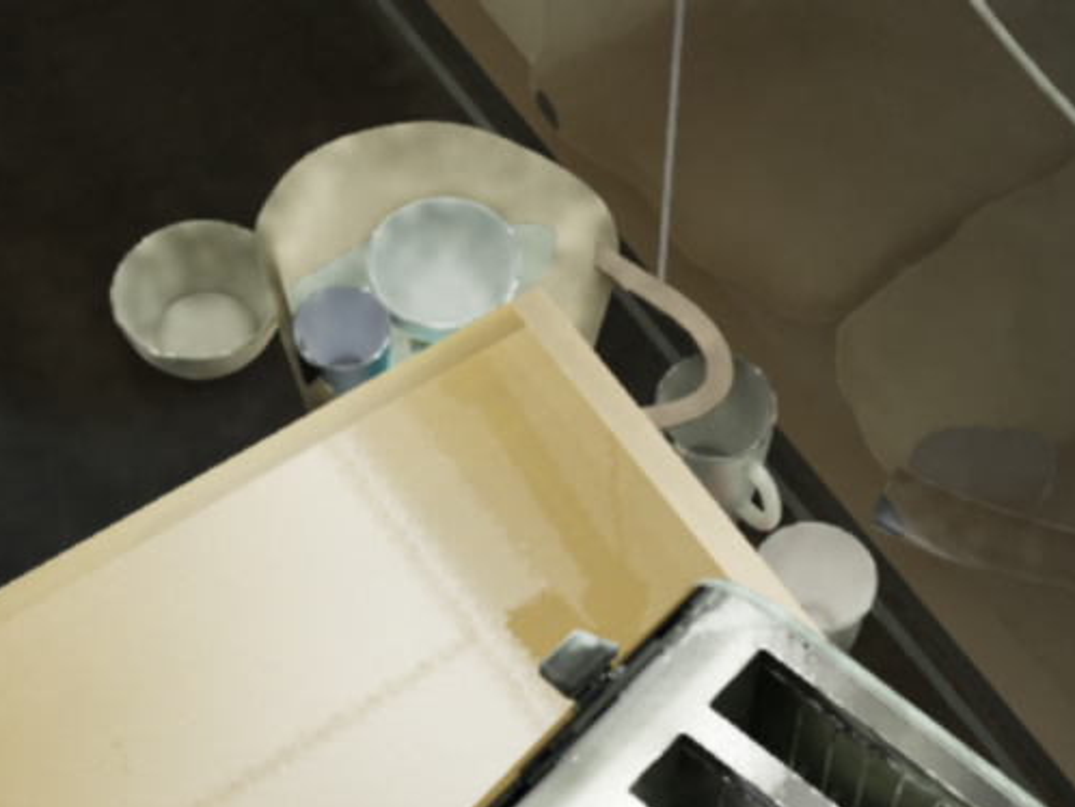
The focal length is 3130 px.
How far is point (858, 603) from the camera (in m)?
2.316
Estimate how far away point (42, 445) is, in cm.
244.2
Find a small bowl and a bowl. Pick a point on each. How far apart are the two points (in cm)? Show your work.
Small bowl: at (434, 277), depth ≈ 231.7 cm
Bowl: at (195, 324), depth ≈ 248.6 cm
Difference in the image plane ≈ 19.7 cm
Depth difference = 248.6 - 231.7 = 16.9 cm
Distance = √(difference in the image plane² + depth difference²) = √(19.7² + 16.9²) = 26.0 cm
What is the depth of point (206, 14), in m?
2.634
